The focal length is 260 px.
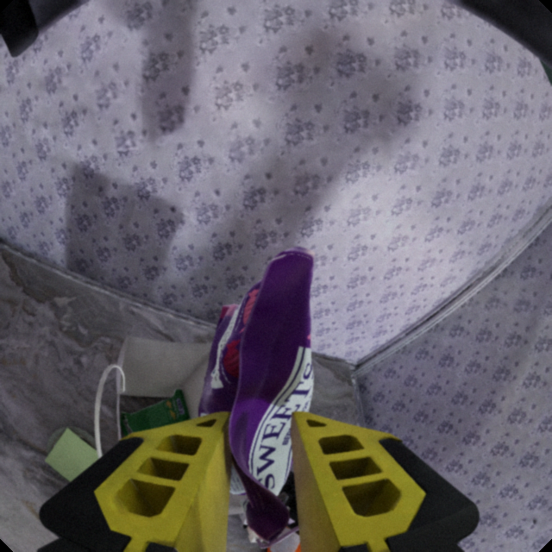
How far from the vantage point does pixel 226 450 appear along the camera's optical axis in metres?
0.068

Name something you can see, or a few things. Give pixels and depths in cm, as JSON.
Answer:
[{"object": "purple snack bag", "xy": [266, 342], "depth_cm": 7.6}, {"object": "paper bag", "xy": [134, 361], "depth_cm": 30.6}]

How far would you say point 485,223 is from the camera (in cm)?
45.1

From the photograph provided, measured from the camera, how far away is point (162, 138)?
33.0 centimetres

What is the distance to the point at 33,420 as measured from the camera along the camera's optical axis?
10.70 inches

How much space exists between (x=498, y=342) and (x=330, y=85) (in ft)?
2.184

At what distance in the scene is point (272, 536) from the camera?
0.185 ft

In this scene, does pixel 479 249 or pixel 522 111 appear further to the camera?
pixel 479 249

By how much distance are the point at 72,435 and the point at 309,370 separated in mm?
440

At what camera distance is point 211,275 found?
0.535 meters

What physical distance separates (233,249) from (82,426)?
0.450 meters

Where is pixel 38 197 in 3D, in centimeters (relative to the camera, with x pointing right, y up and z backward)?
(-48.1, 16.0, -36.0)

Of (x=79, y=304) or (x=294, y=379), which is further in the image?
(x=79, y=304)

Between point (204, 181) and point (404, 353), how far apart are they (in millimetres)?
732

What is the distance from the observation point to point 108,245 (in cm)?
46.3

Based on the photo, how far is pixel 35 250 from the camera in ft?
1.479

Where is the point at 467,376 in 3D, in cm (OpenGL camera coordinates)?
(49.5, -25.9, -51.6)

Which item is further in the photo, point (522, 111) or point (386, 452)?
point (522, 111)
